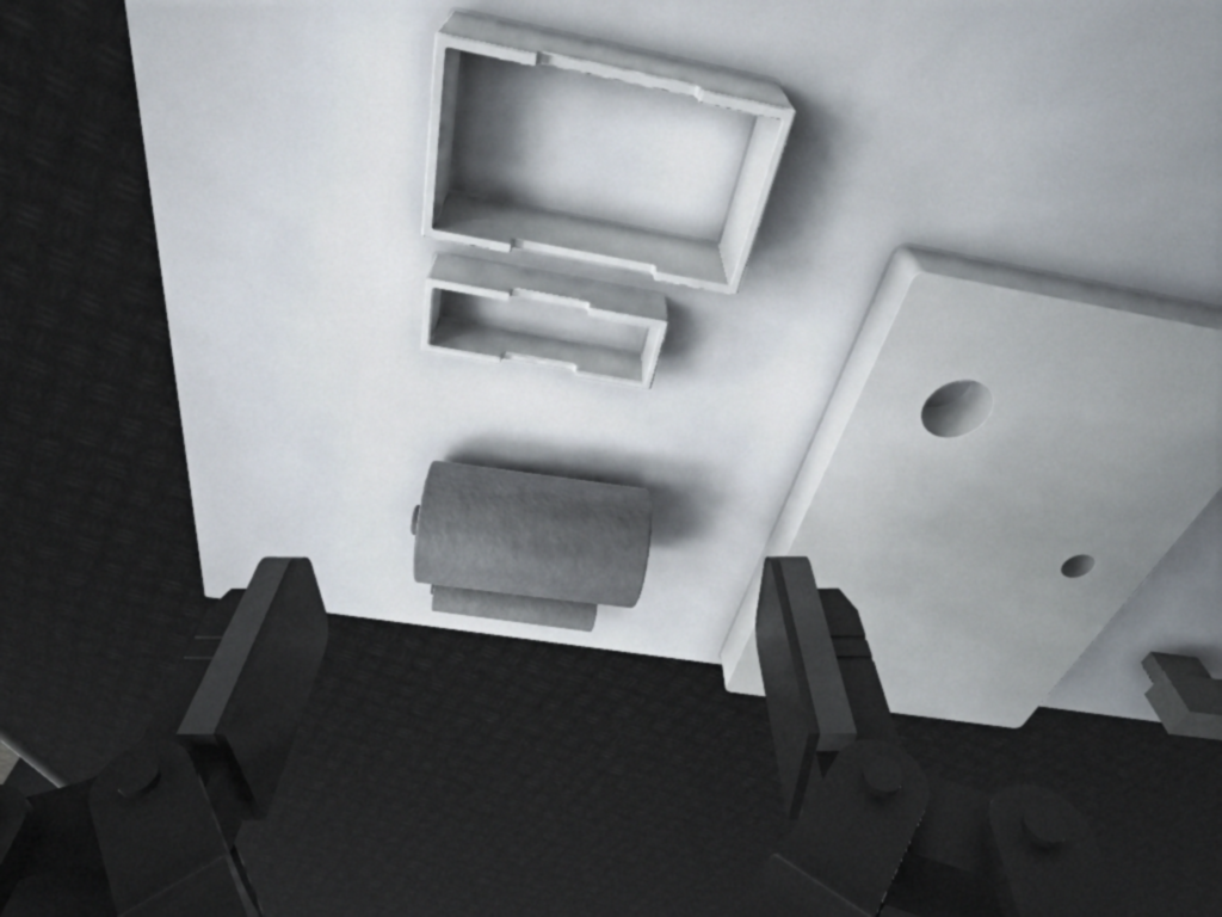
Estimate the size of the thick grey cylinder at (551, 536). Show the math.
True size ≈ 6.0 cm
Opposite edges: (411, 519), (649, 549)
Size in the image = √((649 − 411)² + (549 − 519)²) = 240 px
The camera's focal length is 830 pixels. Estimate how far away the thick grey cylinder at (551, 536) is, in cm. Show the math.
Distance = focal length × true size ÷ size in the image = 830 × 6.0 ÷ 240 = 20.8 cm
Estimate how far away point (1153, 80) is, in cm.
17.1
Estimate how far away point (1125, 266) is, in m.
0.20
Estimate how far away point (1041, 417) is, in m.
0.20
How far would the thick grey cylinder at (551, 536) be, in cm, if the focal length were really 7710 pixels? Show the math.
Distance = focal length × true size ÷ size in the image = 7710 × 6.0 ÷ 240 = 192.8 cm
